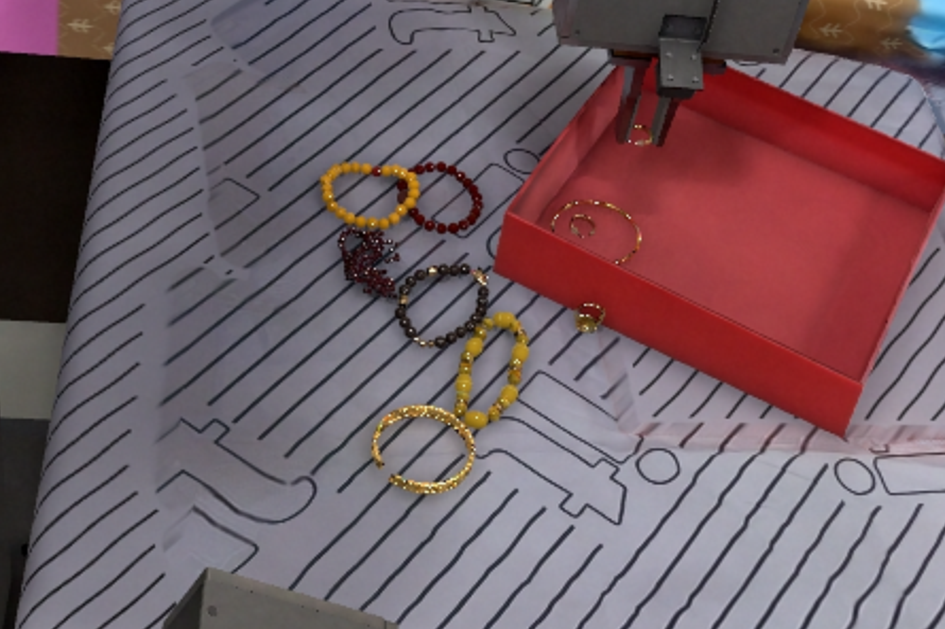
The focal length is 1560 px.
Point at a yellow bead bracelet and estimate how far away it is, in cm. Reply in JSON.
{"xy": [359, 224], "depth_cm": 102.3}
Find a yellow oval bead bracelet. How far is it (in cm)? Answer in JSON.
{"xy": [476, 341], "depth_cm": 95.6}
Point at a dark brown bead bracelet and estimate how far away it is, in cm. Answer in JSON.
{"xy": [404, 290], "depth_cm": 97.6}
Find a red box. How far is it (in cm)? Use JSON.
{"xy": [782, 296], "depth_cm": 103.5}
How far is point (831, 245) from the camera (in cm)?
108.1
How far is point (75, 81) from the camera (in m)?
1.38
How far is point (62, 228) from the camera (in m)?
1.49
